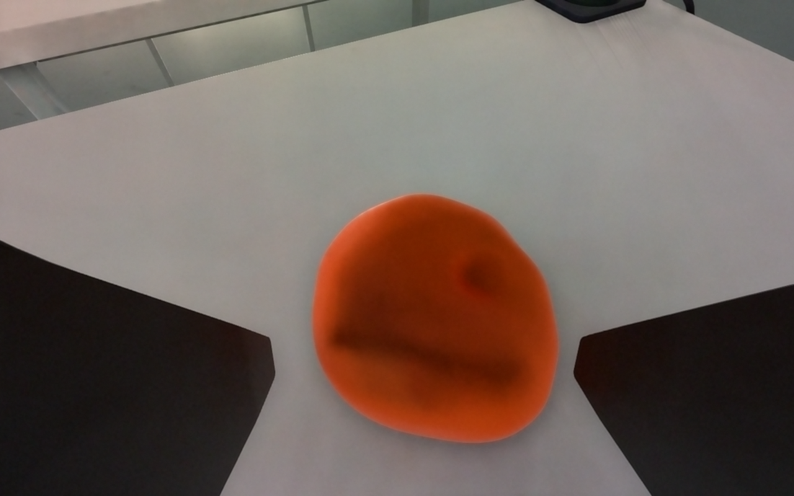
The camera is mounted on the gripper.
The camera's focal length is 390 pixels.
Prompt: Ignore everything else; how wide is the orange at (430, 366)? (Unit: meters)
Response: Close to 0.068 meters.

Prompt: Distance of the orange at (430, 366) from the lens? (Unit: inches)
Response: Maybe 3.4 inches.

